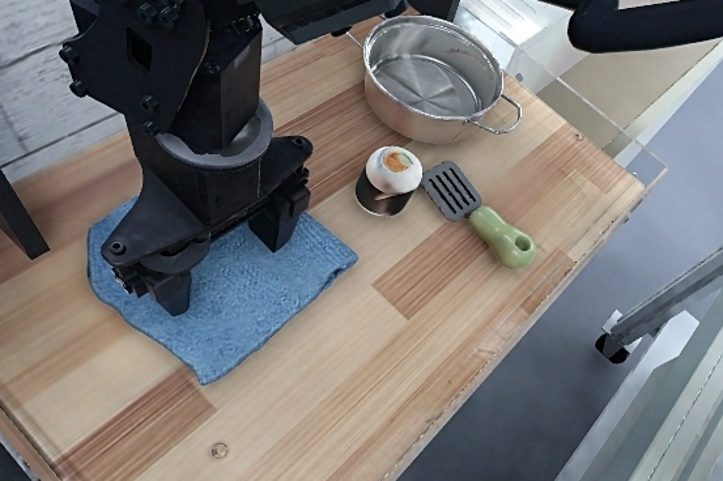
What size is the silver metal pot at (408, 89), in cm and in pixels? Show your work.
True span ≈ 9.7 cm
Edges: (367, 99), (495, 56)
Apparent span = √((495 - 367)² + (99 - 56)²) = 135 px
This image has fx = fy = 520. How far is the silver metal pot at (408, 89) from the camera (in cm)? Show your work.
Depth = focal length × true span / apparent span = 520 × 9.7 / 135 = 37.4 cm
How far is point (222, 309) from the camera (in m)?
0.27
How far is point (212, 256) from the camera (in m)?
0.28
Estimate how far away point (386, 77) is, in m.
0.37
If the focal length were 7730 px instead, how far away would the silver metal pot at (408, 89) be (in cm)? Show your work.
Depth = focal length × true span / apparent span = 7730 × 9.7 / 135 = 555.4 cm
